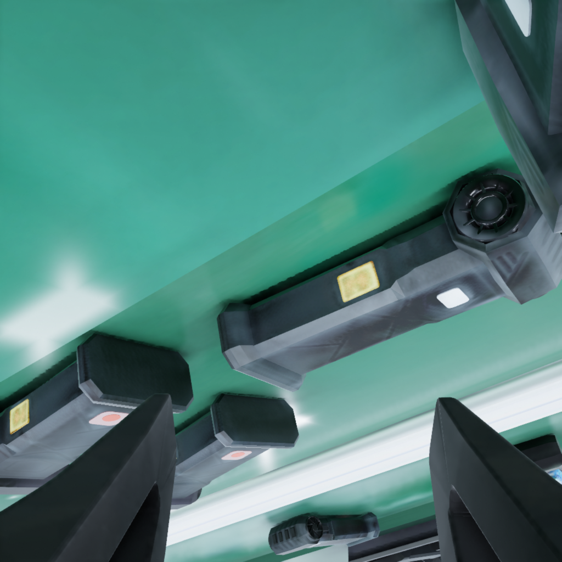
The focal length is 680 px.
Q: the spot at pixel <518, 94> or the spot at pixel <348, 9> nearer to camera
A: The spot at pixel <518, 94>.
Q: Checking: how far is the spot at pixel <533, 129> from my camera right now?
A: Around 5.4 inches.
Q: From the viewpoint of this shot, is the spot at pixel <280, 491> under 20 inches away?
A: No.
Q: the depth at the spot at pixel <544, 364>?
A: Around 20.4 inches.
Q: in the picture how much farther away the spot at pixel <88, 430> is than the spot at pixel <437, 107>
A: Around 5.7 inches.
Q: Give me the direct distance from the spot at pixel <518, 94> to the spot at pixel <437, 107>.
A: Around 2.7 inches.
